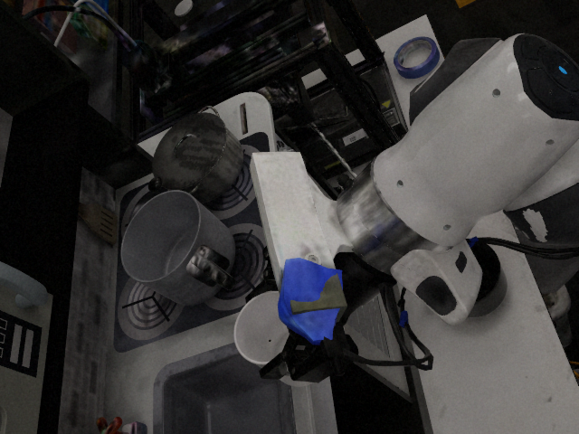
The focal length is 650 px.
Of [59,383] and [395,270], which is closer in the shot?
[395,270]

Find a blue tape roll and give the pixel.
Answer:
(429, 65)

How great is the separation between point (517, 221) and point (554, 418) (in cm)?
65.4

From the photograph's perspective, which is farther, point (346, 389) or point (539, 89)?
point (346, 389)

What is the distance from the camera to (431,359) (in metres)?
0.473

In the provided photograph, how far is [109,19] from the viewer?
102.8 centimetres

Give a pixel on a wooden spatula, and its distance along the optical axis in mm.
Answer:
(99, 215), 913 mm

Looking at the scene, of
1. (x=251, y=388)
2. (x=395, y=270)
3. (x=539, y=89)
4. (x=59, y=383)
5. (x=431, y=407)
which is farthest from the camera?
(x=431, y=407)

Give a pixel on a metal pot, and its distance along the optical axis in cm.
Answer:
[228, 156], 84.5 cm

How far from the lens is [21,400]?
549mm

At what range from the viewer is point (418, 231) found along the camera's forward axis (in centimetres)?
44.1

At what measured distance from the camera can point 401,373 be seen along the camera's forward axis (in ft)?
3.523

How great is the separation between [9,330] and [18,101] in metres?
0.371

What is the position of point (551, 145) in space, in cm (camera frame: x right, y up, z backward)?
(15.9, 4.4, -39.1)

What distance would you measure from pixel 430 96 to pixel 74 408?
55.6 centimetres

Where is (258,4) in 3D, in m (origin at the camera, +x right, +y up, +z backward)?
(-0.052, 0.354, -1.077)

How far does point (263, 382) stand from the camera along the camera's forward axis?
761 mm

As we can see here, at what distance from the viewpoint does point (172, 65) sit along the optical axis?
1102mm

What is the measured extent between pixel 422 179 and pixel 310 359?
18.2 cm

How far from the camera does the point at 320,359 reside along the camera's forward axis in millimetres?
509

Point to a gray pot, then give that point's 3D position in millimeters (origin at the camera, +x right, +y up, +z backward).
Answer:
[194,264], at (-106, -53, -722)
